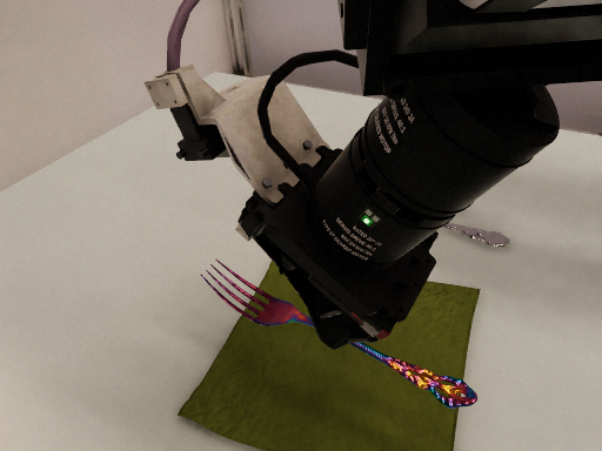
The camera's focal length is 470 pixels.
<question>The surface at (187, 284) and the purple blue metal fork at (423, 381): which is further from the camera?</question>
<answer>the surface at (187, 284)</answer>
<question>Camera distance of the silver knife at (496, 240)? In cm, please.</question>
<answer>~48.1 cm</answer>
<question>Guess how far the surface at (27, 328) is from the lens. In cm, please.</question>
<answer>~44.0 cm</answer>
